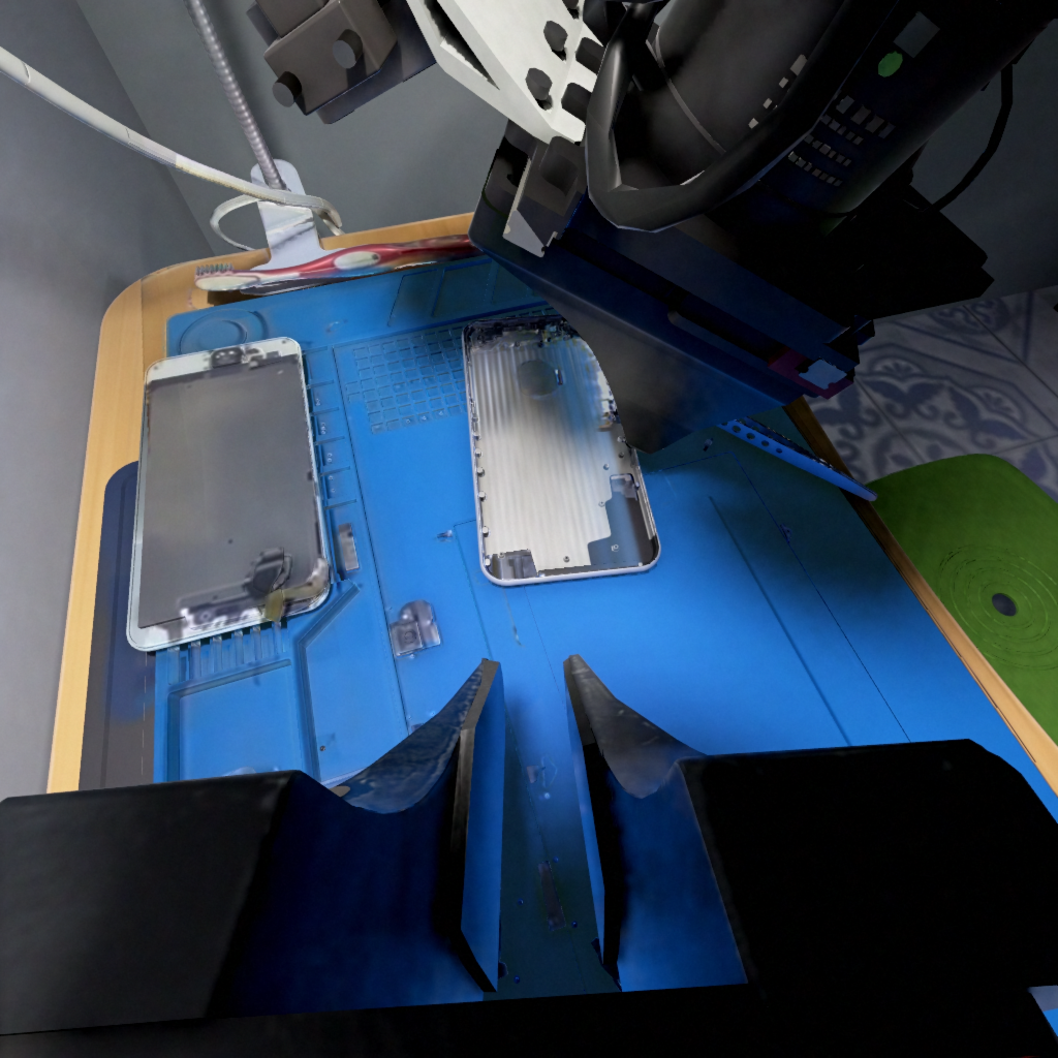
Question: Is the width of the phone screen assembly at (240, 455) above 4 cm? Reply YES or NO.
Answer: YES.

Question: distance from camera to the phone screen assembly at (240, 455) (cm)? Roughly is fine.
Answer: 24 cm.

